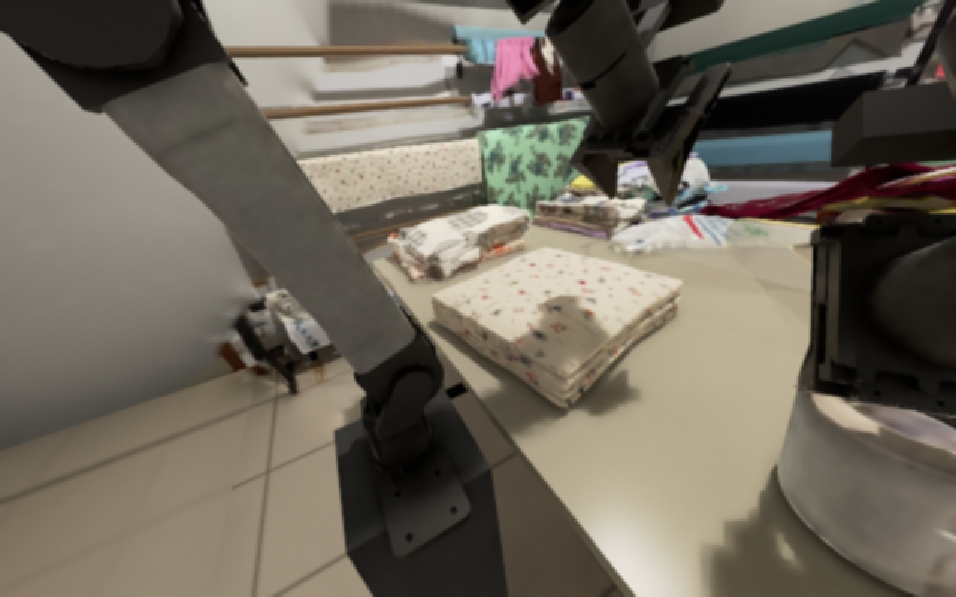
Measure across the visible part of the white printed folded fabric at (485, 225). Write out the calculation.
True span ~ 33.4 cm
Edge pixels: (409, 247), (528, 213)
Apparent span = sqrt((528 - 409)**2 + (247 - 213)**2) = 124 px
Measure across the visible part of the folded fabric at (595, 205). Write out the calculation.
True span ~ 34.5 cm
Edge pixels: (537, 202), (646, 209)
Apparent span = sqrt((646 - 537)**2 + (209 - 202)**2) = 109 px
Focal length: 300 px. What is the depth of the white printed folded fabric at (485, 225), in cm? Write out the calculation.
Depth = focal length * true span / apparent span = 300 * 33.4 / 124 = 80.8 cm
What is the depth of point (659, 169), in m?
0.282
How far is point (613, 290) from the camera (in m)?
0.449
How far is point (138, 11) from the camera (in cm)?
11.6
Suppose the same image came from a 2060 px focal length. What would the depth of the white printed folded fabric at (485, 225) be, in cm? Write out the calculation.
Depth = focal length * true span / apparent span = 2060 * 33.4 / 124 = 554.9 cm
